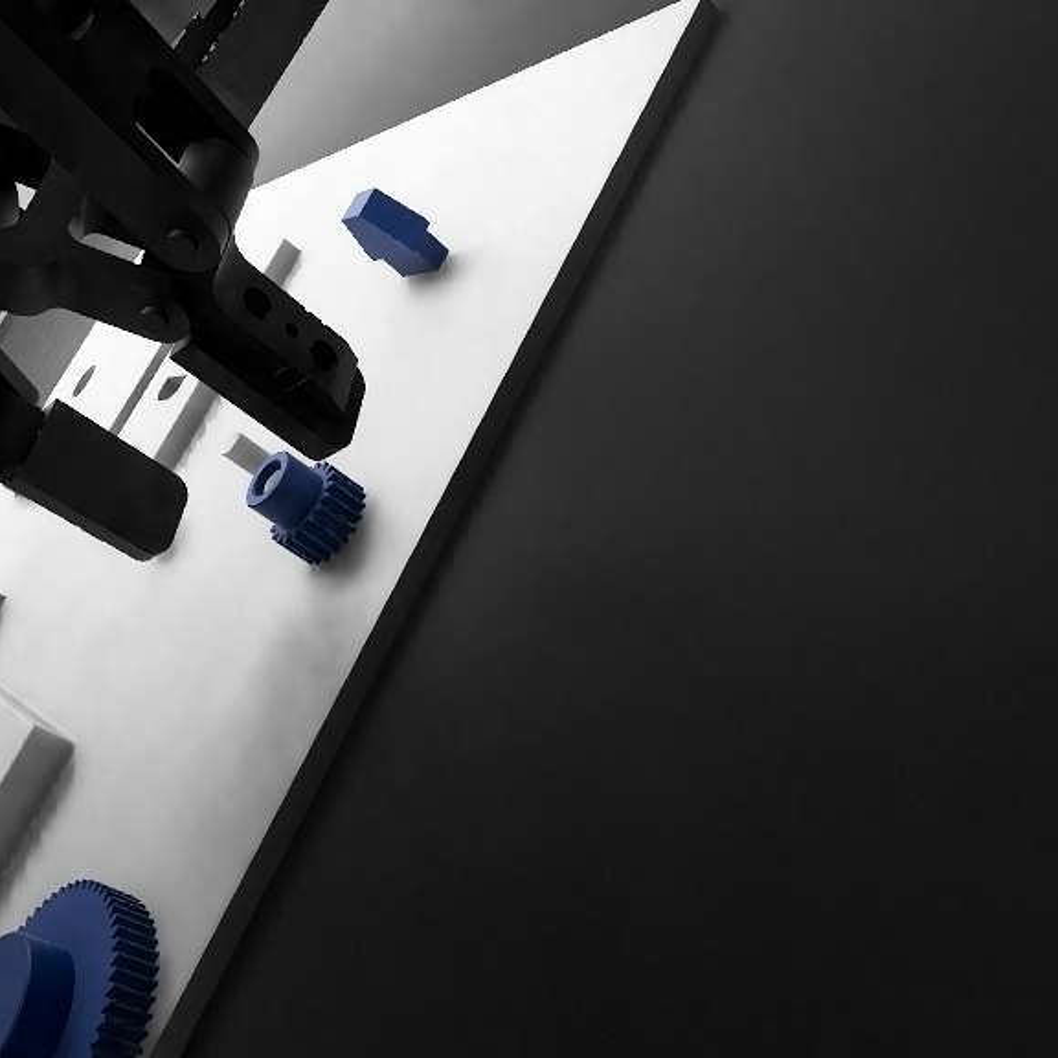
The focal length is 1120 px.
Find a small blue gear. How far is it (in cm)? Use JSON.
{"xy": [305, 517], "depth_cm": 25.8}
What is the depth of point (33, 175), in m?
0.201
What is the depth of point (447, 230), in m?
0.313
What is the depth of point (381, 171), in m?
0.379
